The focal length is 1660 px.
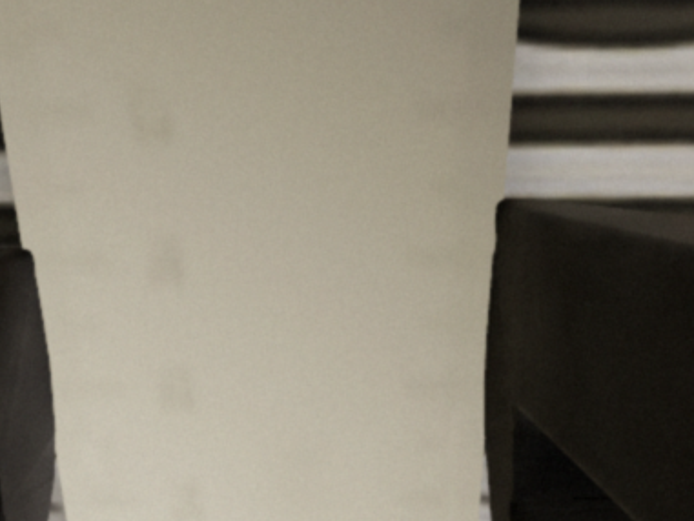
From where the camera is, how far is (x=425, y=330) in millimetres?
96

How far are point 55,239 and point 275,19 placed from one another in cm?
1.9

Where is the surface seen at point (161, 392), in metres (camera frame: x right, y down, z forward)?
(-0.011, 0.008, 0.099)

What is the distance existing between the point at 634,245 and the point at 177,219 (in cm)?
4.0

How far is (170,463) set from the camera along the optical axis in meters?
0.10

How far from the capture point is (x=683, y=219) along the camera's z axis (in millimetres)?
65

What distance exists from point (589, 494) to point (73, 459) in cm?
3.5

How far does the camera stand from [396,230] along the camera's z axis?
0.09 metres

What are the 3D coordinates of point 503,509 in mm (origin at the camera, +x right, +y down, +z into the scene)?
(8, 13, 86)

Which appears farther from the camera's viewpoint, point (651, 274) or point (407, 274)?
point (407, 274)

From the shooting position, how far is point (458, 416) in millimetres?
100

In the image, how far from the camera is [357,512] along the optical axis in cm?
10.6

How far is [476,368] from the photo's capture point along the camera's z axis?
98mm

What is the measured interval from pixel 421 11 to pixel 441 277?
0.69 inches

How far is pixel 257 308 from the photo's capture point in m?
0.09

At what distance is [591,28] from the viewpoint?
109 millimetres

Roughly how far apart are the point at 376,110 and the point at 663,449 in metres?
0.04

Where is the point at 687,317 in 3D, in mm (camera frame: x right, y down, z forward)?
(10, 2, 48)
